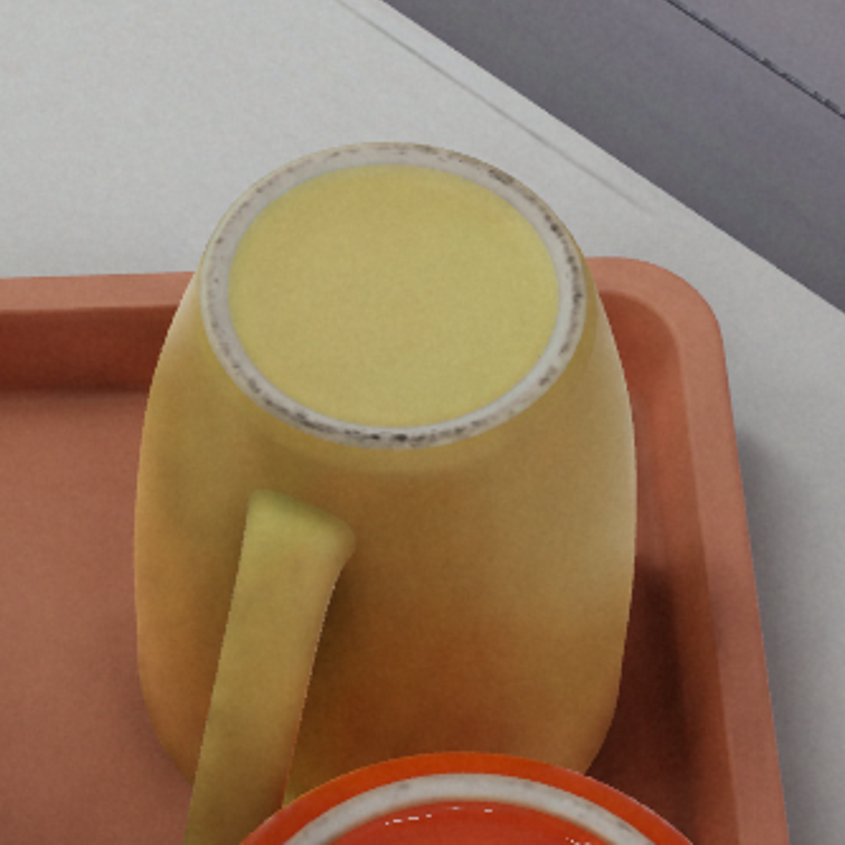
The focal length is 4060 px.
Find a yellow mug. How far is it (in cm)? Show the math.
Pixel: (432, 447)
Edge pixels: (137, 493), (636, 493)
Span in the image = 636 - 137 = 499 px
Real span ~ 7.5 cm
Depth = focal length * real span / span in the image = 4060 * 7.5 / 499 = 61.0 cm
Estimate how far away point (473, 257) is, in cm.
59.9
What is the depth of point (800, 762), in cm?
68.7
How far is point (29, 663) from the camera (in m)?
0.68
